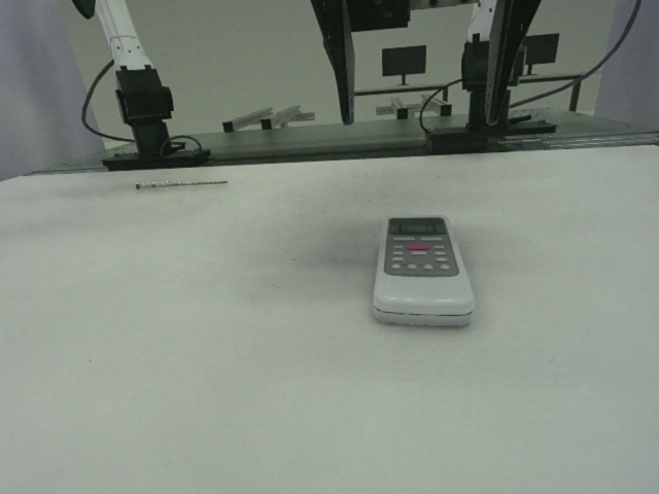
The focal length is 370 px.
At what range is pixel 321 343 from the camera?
195mm

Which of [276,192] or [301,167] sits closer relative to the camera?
[276,192]

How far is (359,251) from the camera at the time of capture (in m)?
0.293

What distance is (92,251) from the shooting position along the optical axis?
0.335 meters

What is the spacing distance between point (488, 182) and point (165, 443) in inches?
16.48

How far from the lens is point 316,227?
347mm

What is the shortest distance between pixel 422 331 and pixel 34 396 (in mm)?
193

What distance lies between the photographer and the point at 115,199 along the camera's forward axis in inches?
19.70

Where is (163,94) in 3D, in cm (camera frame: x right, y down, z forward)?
(-29.4, -27.1, 65.4)

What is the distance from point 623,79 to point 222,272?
888 millimetres

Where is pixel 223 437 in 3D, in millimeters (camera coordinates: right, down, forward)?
(-42, 76, 147)

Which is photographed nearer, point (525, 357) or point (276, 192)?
point (525, 357)

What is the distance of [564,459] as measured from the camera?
12.8cm

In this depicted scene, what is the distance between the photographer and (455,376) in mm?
167

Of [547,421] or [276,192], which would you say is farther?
[276,192]

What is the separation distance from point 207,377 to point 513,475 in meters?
0.133

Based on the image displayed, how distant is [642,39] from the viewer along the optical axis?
68.4cm
